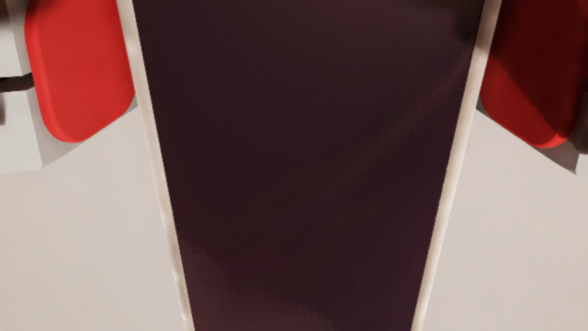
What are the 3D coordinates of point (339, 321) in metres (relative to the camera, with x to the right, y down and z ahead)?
(0.014, 0.049, 0.179)

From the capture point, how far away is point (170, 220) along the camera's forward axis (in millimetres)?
154

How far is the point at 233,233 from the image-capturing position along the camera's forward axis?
15.6 centimetres

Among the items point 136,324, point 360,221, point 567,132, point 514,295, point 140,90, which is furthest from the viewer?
point 136,324

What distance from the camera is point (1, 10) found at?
0.311 feet

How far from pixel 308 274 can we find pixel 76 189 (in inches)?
4.32

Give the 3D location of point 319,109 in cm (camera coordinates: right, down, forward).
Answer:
(0.6, -1.2, 12.9)

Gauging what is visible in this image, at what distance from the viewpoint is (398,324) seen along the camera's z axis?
0.587 feet

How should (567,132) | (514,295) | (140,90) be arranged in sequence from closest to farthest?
1. (567,132)
2. (140,90)
3. (514,295)

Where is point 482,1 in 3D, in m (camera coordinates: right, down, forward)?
(0.037, -0.032, 0.111)

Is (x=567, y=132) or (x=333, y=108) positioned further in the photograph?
(x=333, y=108)

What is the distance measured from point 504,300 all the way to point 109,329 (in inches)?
7.53

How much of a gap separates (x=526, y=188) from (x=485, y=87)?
106mm

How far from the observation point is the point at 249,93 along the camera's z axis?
127mm

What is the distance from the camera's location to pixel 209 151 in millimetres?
137

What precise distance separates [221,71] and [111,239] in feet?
0.474

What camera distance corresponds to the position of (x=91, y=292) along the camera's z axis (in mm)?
268

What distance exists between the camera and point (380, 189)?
5.64 inches

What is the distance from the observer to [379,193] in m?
0.144

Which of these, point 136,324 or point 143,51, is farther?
point 136,324

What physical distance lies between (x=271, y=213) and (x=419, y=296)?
0.178 ft

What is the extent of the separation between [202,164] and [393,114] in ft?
0.156

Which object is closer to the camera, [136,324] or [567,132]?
[567,132]
